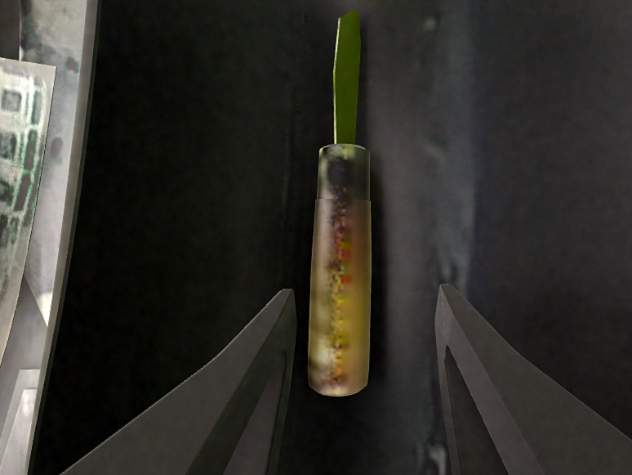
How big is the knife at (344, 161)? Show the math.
True size ~ 16.4 cm
Opposite edges: (337, 396), (350, 12)
Apparent size = sqrt((350 - 337)**2 + (396 - 12)**2) = 384 px
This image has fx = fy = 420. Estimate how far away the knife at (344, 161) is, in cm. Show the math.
Depth = focal length * true size / apparent size = 420 * 16.4 / 384 = 17.9 cm
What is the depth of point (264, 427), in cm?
9.2
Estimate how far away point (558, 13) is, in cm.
14.3
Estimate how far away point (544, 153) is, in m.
0.15
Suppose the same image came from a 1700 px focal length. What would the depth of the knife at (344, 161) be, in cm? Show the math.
Depth = focal length * true size / apparent size = 1700 * 16.4 / 384 = 72.6 cm
